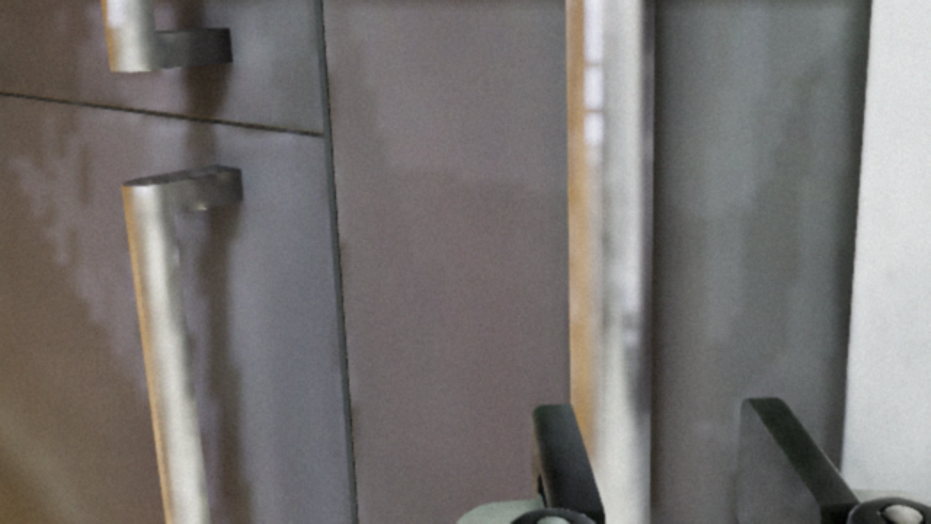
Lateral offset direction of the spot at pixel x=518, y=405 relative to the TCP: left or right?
left
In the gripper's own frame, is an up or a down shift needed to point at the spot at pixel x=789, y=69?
up
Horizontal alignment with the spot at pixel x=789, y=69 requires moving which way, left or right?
right
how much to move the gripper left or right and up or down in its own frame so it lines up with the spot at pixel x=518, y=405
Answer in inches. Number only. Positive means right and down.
-0.7, 0.8
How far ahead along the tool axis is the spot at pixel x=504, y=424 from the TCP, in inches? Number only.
2.7
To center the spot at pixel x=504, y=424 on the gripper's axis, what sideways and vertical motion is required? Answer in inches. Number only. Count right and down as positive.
-0.8, 1.0
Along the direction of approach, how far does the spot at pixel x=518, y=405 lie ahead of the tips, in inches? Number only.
2.6
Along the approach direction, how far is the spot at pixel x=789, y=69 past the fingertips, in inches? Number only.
0.8
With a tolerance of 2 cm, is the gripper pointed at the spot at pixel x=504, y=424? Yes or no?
No
